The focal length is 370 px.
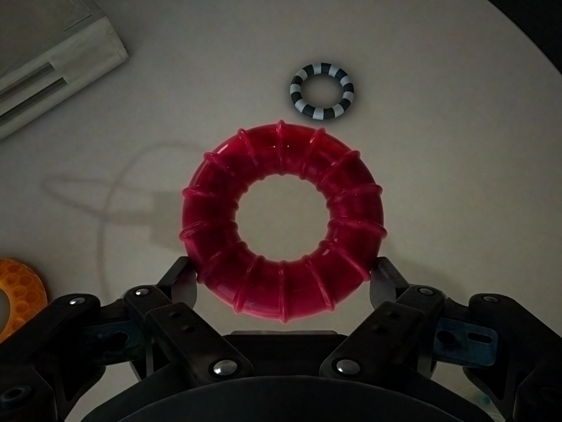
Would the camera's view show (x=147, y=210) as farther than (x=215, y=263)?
Yes

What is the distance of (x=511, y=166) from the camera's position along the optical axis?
1.099 ft

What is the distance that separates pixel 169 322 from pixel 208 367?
0.02m

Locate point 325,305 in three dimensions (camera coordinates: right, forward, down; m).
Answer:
(0.018, 0.153, 0.039)

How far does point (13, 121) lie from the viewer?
335mm

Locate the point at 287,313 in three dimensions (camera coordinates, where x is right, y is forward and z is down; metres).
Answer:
(0.003, 0.151, 0.042)

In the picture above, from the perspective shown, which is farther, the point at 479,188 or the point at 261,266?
the point at 479,188

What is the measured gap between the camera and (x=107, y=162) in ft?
1.10

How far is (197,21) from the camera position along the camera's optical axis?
0.38 m

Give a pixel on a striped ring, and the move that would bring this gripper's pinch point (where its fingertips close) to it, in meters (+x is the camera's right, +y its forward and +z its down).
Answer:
(345, 99), offset (0.059, 0.165, -0.131)

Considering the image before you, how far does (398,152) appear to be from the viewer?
339 millimetres

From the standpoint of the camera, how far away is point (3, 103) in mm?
315

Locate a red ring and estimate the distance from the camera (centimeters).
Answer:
[279,153], 17.1 centimeters

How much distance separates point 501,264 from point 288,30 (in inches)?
11.78

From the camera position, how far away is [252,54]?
1.218 ft

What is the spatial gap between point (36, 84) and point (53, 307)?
11.51 inches

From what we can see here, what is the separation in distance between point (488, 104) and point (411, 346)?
1.113ft

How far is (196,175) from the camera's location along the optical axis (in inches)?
6.65

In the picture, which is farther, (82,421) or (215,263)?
(215,263)
